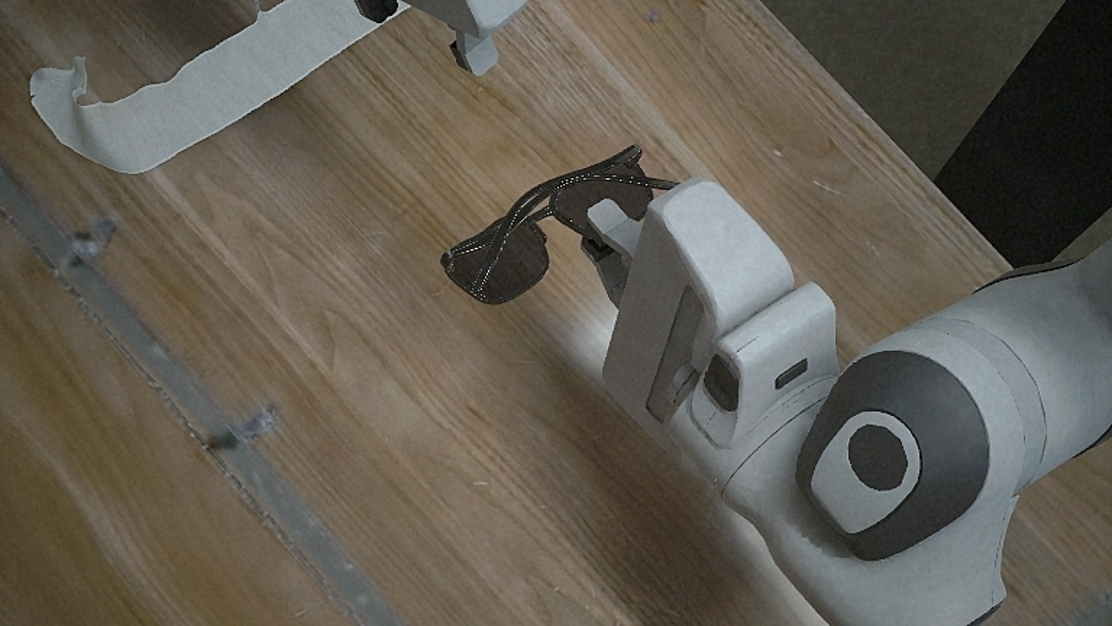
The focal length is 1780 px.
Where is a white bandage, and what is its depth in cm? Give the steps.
Location: (217, 99)
Endpoints: (52, 129), (338, 52)
Size in the image = √((338 − 52)² + (129 − 52)²) = 296 px
Physical size ≈ 19.8 cm
Depth = focal length × physical size ÷ size in the image = 1780 × 19.8 ÷ 296 = 119.1 cm
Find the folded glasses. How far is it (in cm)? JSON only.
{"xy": [524, 263], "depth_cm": 97.6}
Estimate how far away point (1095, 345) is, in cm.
86.7
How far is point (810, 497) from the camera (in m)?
0.859
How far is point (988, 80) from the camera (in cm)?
214.6
